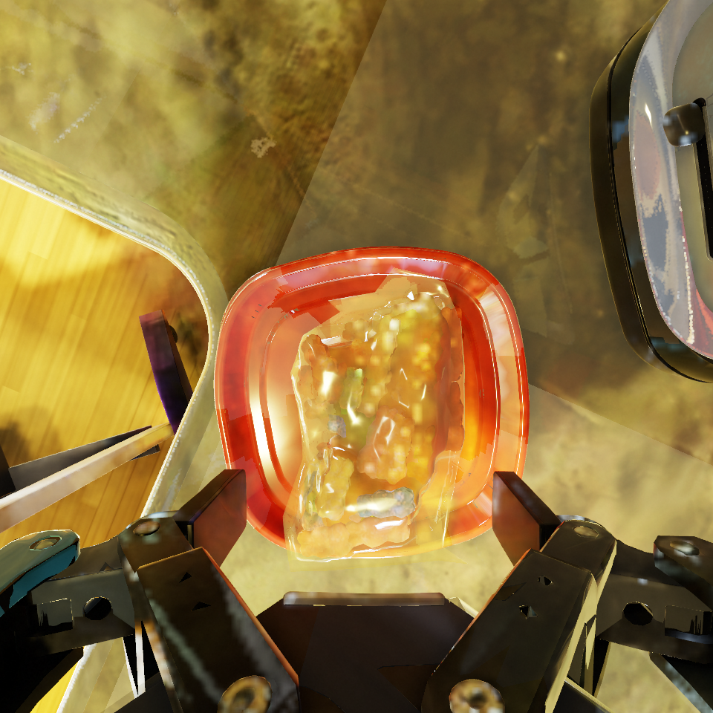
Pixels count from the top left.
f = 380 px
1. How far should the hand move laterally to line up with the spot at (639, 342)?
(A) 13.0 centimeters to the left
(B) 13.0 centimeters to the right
B
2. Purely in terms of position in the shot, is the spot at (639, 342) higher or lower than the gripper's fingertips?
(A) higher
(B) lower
A
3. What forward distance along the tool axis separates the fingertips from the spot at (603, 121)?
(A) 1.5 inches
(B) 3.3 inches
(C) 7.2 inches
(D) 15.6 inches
A
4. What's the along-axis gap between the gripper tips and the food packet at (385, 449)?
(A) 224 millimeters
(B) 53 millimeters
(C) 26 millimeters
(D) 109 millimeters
C
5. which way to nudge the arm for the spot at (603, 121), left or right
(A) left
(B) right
B
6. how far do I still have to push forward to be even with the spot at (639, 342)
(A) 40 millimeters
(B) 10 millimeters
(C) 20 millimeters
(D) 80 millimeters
A
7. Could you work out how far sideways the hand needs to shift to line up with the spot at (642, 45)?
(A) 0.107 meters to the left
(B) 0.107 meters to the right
B
